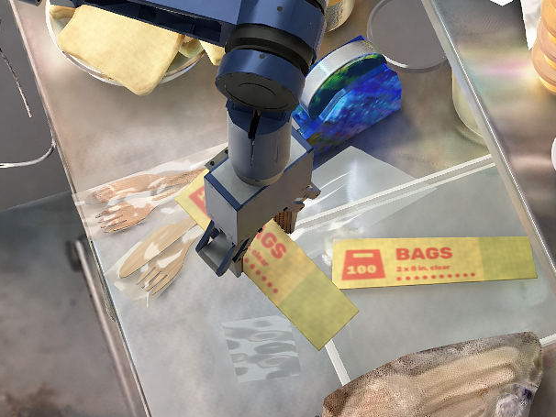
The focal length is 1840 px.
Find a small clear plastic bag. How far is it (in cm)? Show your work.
Position in the image: (261, 341)
Endpoints: (230, 353), (295, 344)
Span in pixels = √((295 - 230)² + (353 - 344)²) = 66 px
True span ≈ 6.0 cm
Distance from the camera = focal length · true span / span in pixels = 1840 · 6.0 / 66 = 167.3 cm
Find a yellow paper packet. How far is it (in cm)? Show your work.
Position in the image: (281, 280)
Endpoints: (274, 304), (316, 264)
Span in pixels = √((316 - 274)² + (304 - 264)²) = 58 px
True span ≈ 5.2 cm
Distance from the camera = focal length · true span / span in pixels = 1840 · 5.2 / 58 = 165.0 cm
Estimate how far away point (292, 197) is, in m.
1.512
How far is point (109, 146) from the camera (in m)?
1.802
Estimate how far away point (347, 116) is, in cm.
177.8
